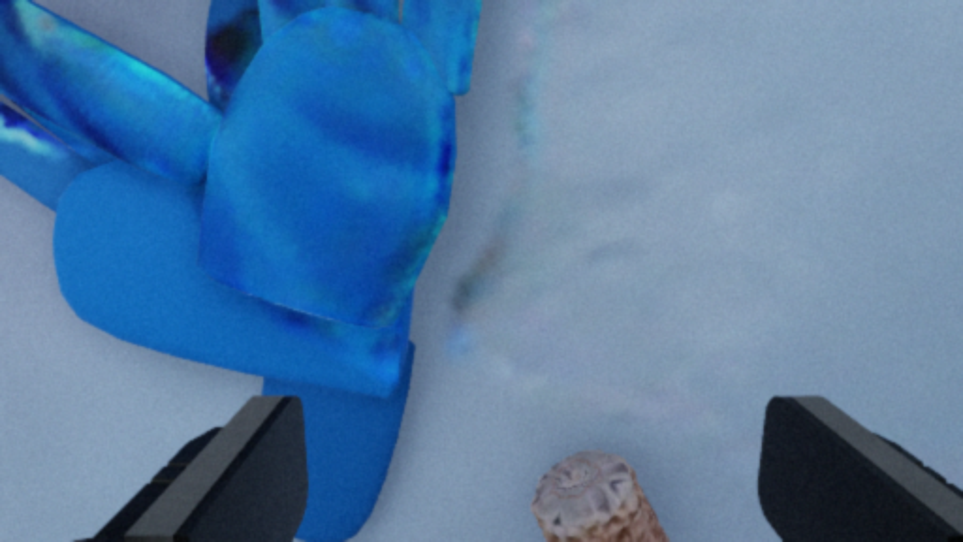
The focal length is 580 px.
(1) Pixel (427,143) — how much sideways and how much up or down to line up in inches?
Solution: left: 1.0 inches, up: 2.0 inches
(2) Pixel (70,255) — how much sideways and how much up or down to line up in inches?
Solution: left: 6.0 inches, up: 0.5 inches
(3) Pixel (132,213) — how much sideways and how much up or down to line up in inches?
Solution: left: 5.0 inches, up: 1.1 inches
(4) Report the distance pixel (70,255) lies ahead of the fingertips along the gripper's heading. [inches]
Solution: 4.2 inches
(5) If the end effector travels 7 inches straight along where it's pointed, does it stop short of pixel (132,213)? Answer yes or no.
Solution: no
